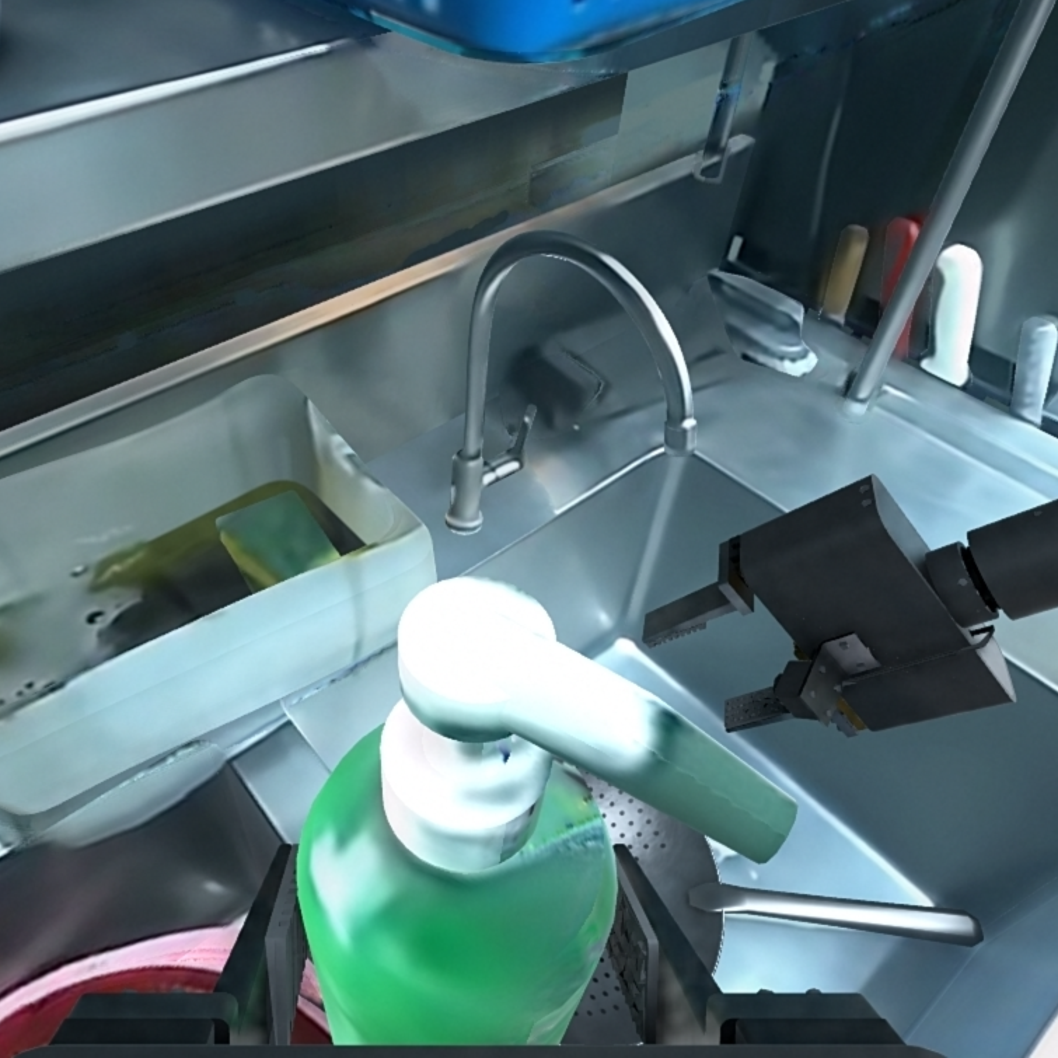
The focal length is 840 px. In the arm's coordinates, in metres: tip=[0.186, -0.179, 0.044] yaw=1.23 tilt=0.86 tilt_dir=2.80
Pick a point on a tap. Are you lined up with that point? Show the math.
Tap: at (580, 254)
Spot straight below the gripper: (445, 986)
Offset right in the picture ≈ 0.093 m
Offset up in the picture ≈ 0.386 m
Picture right, in the arm's axes = (cos(yaw), sin(yaw)) = (cos(1.23), sin(1.23)) = (0.334, 0.942)
Picture up, in the arm's axes = (-sin(yaw), cos(yaw)) = (-0.942, 0.334)
Move = offset right · picture right + offset up · picture up = 0.093 · (0.334, 0.942) + 0.386 · (-0.942, 0.334) = (-0.333, 0.217) m
New position = tip + move = (0.186, -0.179) + (-0.333, 0.217) = (-0.147, 0.038) m
Length of the move = √((-0.333)² + 0.217²) = 0.397 m
Lined up (within 0.02 m)? 0.397 ≥ 0.02, so no
